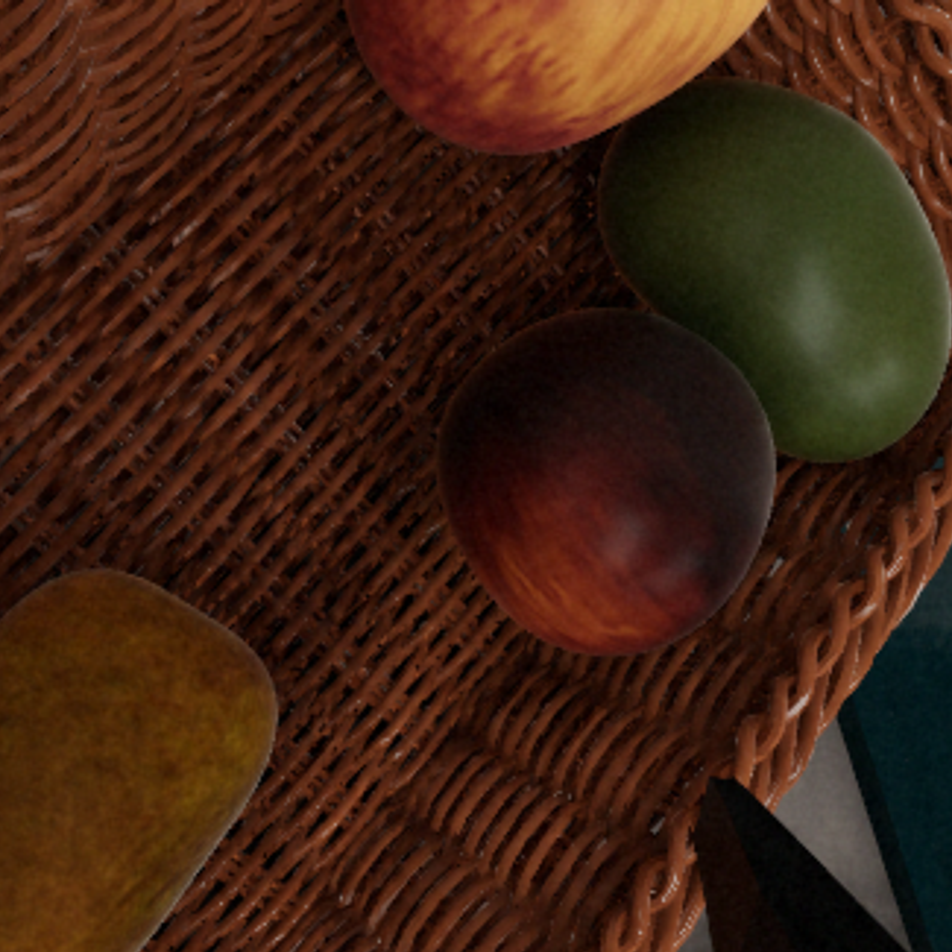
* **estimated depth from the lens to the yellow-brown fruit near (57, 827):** 15.8cm
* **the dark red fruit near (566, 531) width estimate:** 6.0cm
